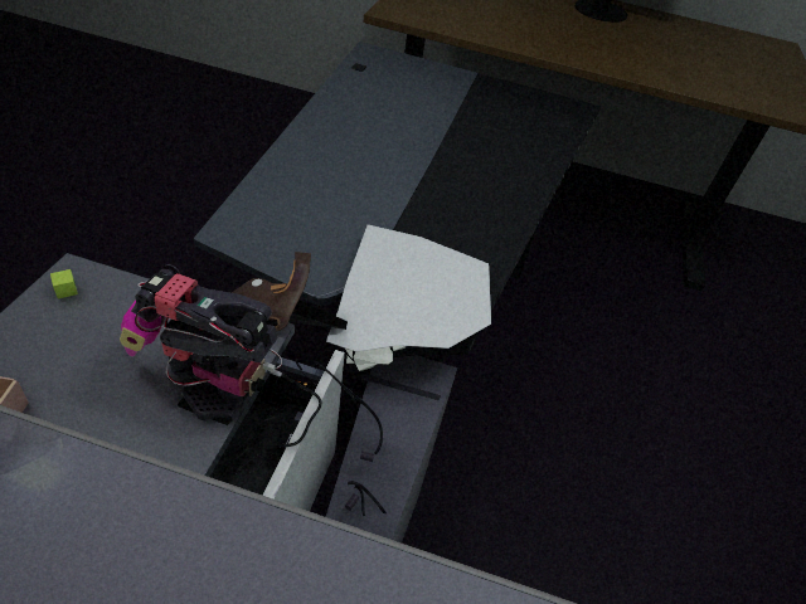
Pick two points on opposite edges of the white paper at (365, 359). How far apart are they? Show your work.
Physical span ≈ 8.3 cm
Edge pixels: (346, 360), (392, 358)
Apparent span = sqrt((392 - 346)^2 + (360 - 358)^2) = 46 px
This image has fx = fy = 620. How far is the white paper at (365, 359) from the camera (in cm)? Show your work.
Depth = focal length * physical span / apparent span = 620 * 8.3 / 46 = 111.9 cm
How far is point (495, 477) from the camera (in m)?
1.704
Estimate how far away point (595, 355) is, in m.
2.078
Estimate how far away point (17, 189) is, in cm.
229.6
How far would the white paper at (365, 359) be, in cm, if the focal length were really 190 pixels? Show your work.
Depth = focal length * physical span / apparent span = 190 * 8.3 / 46 = 34.3 cm
